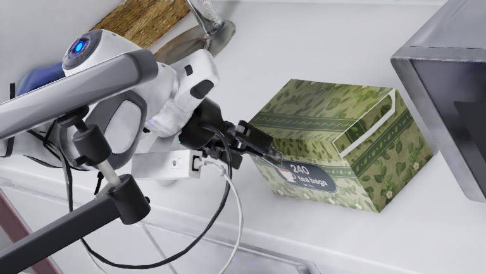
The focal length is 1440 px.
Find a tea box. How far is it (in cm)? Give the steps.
Location: (363, 148)
Edges: (335, 205), (345, 84)
Size in the image = √((345 − 335)² + (205 − 84)²) = 121 px
Physical size ≈ 17.7 cm
Distance = focal length × physical size / size in the image = 1440 × 17.7 / 121 = 210.6 cm
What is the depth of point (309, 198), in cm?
215.5
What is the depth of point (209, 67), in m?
1.922
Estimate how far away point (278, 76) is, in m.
2.588
